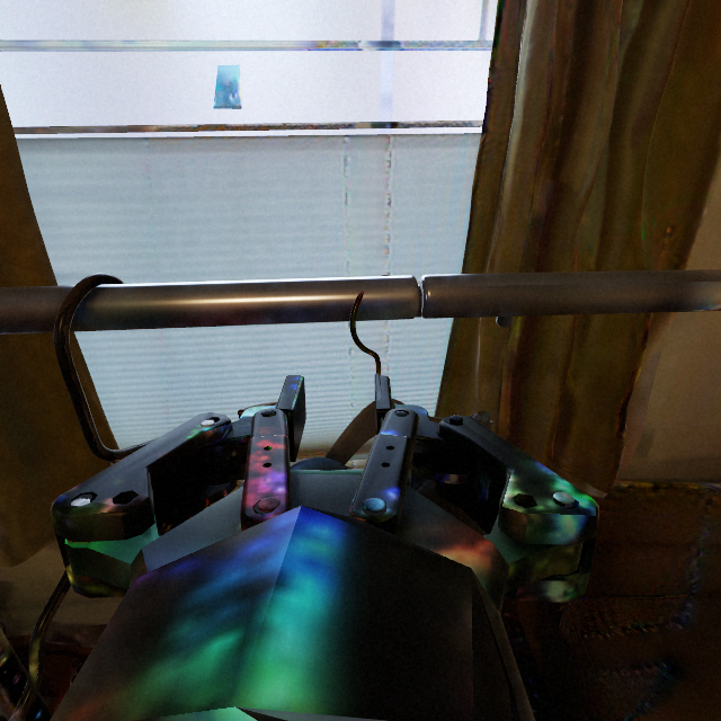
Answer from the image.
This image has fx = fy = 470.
1. Compute the depth of the dark clothes hanger near (68, 367) in camera coordinates.
Roughly 21.3 cm from the viewpoint.
2. Find out if the spot at pixel (552, 306) is farther than 10 cm from the camera
(yes/no)
Yes
3. From this vantage point, how far off is the spot at pixel (73, 456)?
The depth is 125.4 cm.
4. How far into the scene is the spot at pixel (59, 297), counting from the camera?
Close to 21.8 cm.
5. Is the spot at pixel (472, 588) farther from the camera than the metal clothes rack near (207, 296)? (yes/no)
No
6. Which is nearer to us in this shot, the spot at pixel (481, 652) or the spot at pixel (650, 108)?
It looks like the spot at pixel (481, 652) is nearer.
7. How far does the camera sit from the spot at pixel (549, 245)?
Roughly 100.9 cm.
8. I'm wondering how far the metal clothes rack near (207, 296) is from the dark clothes hanger near (68, 367).
That's roughly 6.9 cm.
